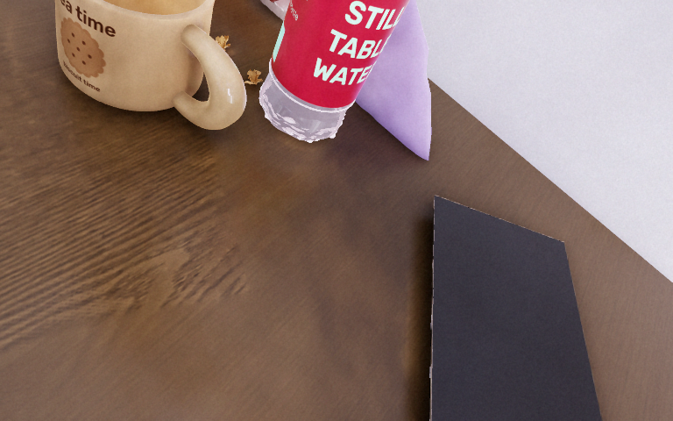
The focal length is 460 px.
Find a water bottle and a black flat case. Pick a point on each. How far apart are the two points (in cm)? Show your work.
Water bottle: at (348, 40), depth ≈ 27.7 cm
Black flat case: at (524, 338), depth ≈ 30.4 cm
Offset across the image ≈ 22.3 cm
Depth offset = 30.4 − 27.7 = 2.7 cm
Total distance = √(offset across the image² + depth offset²) = √(22.3² + 2.7²) = 22.5 cm
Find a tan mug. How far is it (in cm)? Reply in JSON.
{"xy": [156, 70], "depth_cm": 28.1}
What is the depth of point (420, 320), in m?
0.30
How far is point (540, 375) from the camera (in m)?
0.29
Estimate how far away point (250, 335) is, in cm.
25.0
